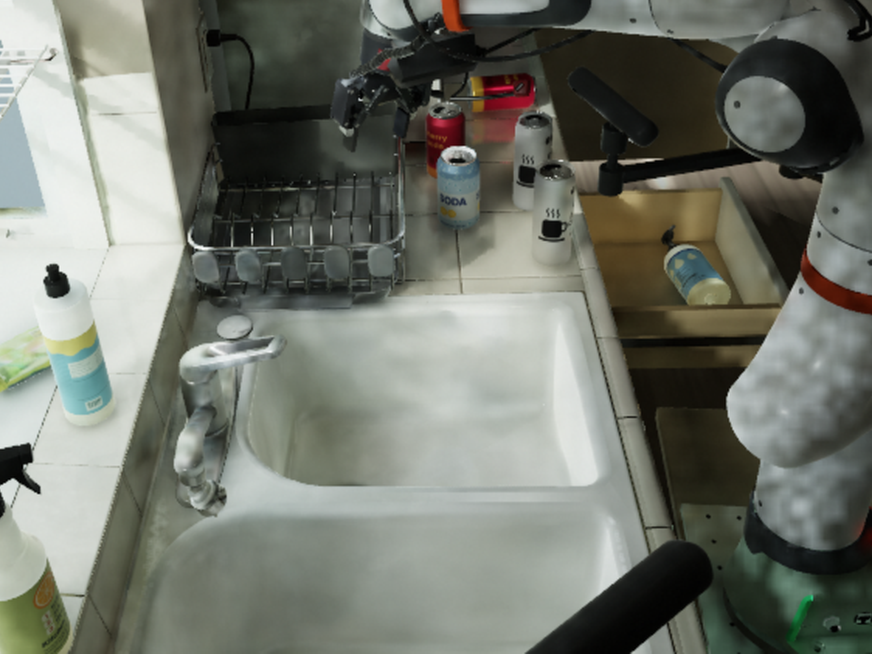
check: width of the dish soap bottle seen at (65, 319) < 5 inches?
yes
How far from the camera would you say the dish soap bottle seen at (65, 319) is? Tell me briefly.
44.0 inches, roughly.
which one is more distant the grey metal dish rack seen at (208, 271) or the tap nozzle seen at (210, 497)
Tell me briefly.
Looks like the grey metal dish rack.
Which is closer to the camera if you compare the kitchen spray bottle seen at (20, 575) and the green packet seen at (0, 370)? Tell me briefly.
The kitchen spray bottle is nearer.
